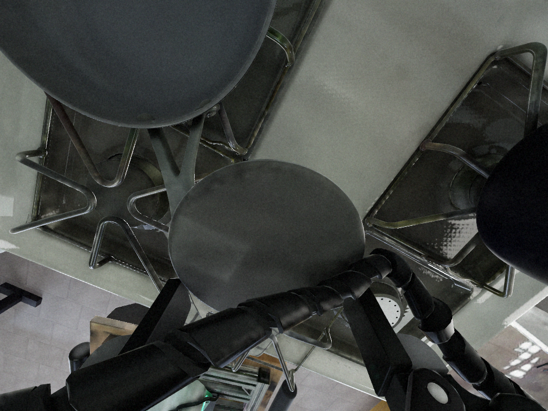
Measure how far the spot at <328, 104> and the grate near <120, 176> are from each other.
Answer:
Roughly 23.6 cm.
If I'm looking through this camera, how far away is the spot at <448, 263>?
Answer:
Estimated at 22.7 cm.
distance camera the grate near <120, 176>
Answer:
The grate near <120, 176> sits about 19.7 cm away.
Relative to the camera, is the spot at <469, 337> nearer than the spot at <328, 104>? True or false?
Answer:
False
Compute the depth difference, the spot at <534, 21> minus the spot at <329, 192>.
Answer:
That's about 10.8 cm.
Assess if the spot at <65, 186> is at a larger distance from the camera than the spot at <341, 356>. True or false?
Answer:
False
distance the spot at <65, 186> and the spot at <329, 192>
Answer:
Best guess: 36.4 cm.
